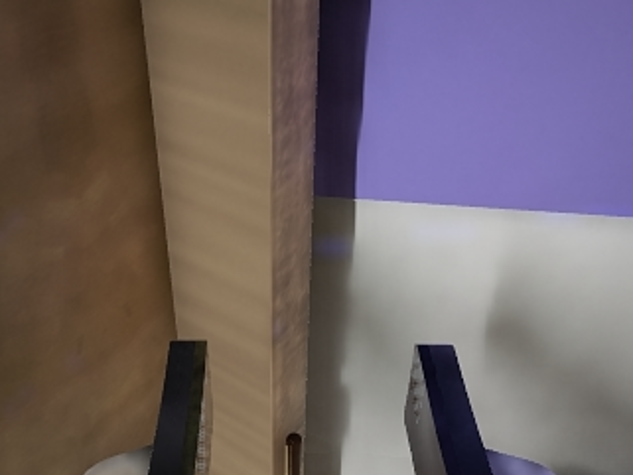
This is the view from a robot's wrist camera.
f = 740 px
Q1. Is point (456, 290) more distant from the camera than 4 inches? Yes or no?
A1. Yes.

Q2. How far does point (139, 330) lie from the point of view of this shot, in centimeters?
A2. 19.1 centimeters.

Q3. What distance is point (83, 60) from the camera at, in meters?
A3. 0.148 meters.

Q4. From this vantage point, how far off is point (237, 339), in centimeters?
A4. 19.2 centimeters.

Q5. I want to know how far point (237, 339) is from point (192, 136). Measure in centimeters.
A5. 5.6 centimeters.

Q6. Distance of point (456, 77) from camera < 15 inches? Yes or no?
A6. Yes.

